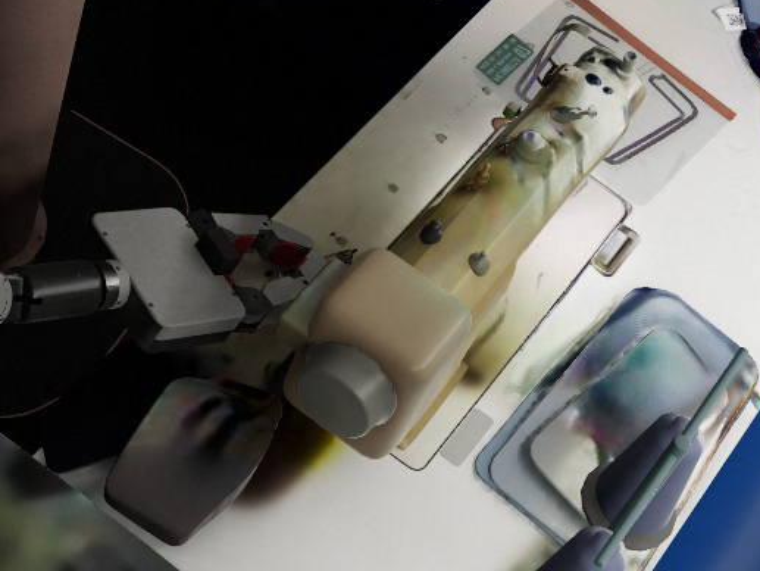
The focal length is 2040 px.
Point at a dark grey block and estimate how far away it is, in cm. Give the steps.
Location: (206, 452)
Opposite edges: (142, 418), (245, 486)
Size in the image = sqrt((245 - 142)^2 + (486 - 418)^2) = 123 px
Actual size: about 11.6 cm
Distance from the camera = focal length * actual size / size in the image = 2040 * 11.6 / 123 = 192.4 cm
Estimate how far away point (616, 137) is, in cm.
210.1
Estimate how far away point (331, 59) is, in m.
3.019
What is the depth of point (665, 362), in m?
2.179
